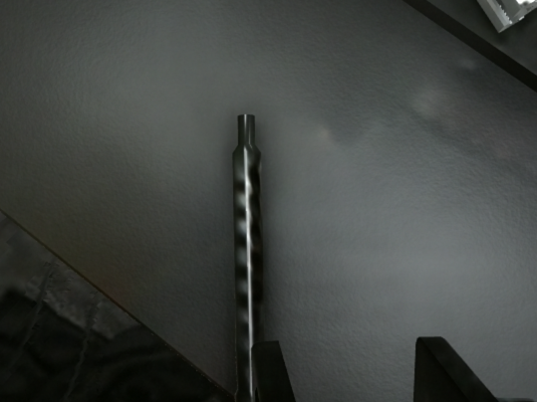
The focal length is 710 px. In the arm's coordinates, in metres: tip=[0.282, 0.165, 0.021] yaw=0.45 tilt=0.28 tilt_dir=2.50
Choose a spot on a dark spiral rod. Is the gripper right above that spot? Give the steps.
Dark spiral rod: pixel (253, 316)
Spot straight below the gripper: (335, 333)
Error right in the image ≈ -0.027 m
Error up in the image ≈ 0.008 m
Image right, in the arm's axes = (cos(yaw), sin(yaw)) = (cos(0.45), sin(0.45)) = (0.900, 0.435)
Image up, in the arm's axes = (-sin(yaw), cos(yaw)) = (-0.435, 0.900)
Move = error right × image right + error up × image up = -0.027 × (0.900, 0.435) + 0.008 × (-0.435, 0.900) = (-0.028, -0.005) m
New position = tip + move = (0.282, 0.165) + (-0.028, -0.005) = (0.254, 0.160) m
Distance to move = √((-0.028)² + (-0.005)²) = 0.028 m
Lined up (within 0.02 m)? 0.028 ≥ 0.02, so no
